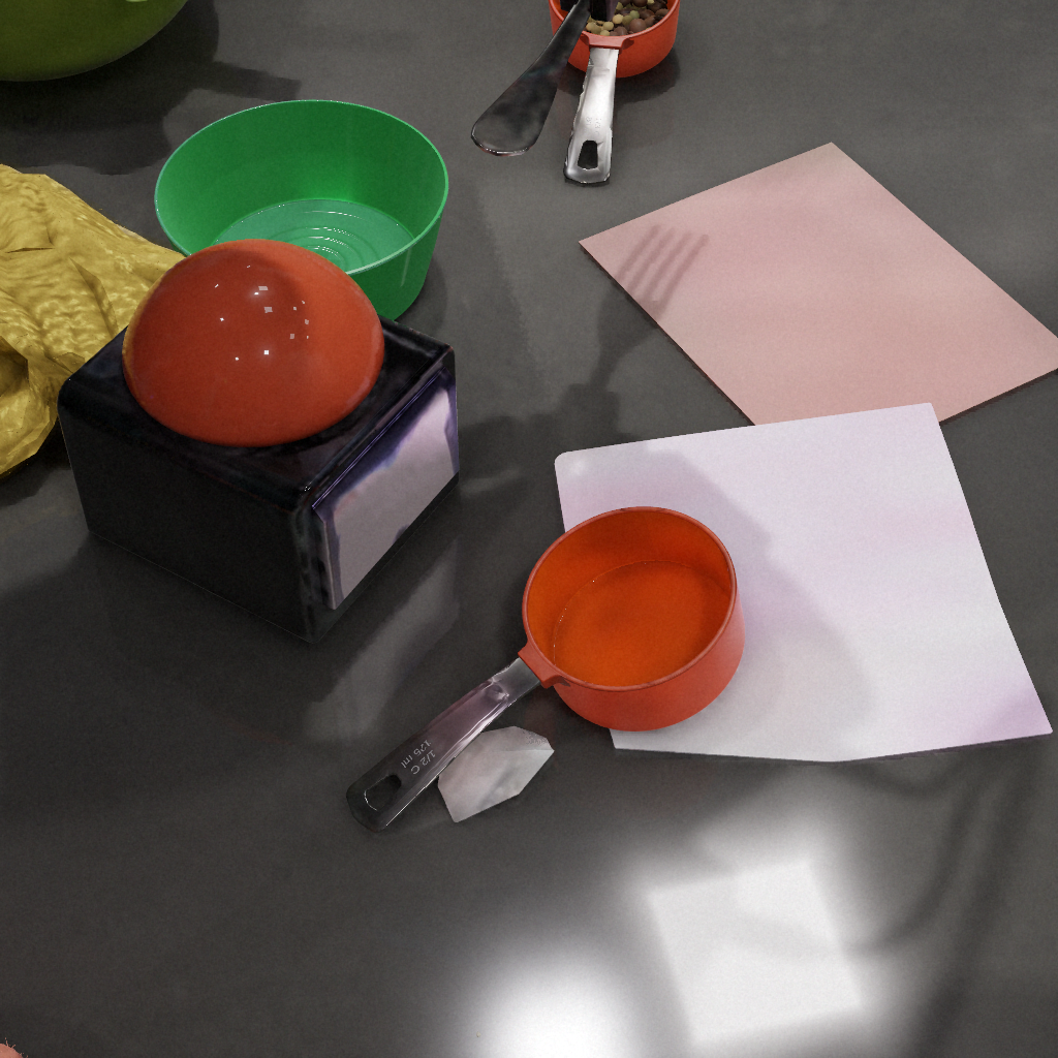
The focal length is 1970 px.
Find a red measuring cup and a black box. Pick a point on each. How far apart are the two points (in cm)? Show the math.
Red measuring cup: pixel (643, 655), depth ≈ 68.3 cm
Black box: pixel (248, 450), depth ≈ 66.0 cm
Offset across the image ≈ 15.1 cm
Depth offset = 68.3 - 66.0 = 2.3 cm
Total distance = √(offset across the image² + depth offset²) = √(15.1² + 2.3²) = 15.3 cm
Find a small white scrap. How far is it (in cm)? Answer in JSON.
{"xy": [493, 770], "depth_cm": 65.8}
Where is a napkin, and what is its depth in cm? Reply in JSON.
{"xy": [770, 313], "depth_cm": 81.6}
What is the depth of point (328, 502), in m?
0.657
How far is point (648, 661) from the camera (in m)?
0.681
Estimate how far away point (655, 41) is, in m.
0.912
